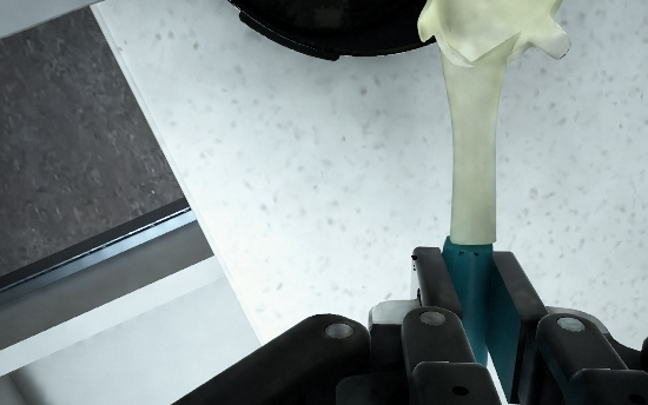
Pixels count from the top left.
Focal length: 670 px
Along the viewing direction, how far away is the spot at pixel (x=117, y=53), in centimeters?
26.2 centimeters
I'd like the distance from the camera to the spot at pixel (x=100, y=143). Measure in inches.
44.2 inches
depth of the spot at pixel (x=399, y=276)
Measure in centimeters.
30.2 centimeters
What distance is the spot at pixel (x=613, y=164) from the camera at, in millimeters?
304 millimeters
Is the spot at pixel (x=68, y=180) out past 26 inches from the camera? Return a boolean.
true
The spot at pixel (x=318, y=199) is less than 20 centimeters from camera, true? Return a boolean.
false
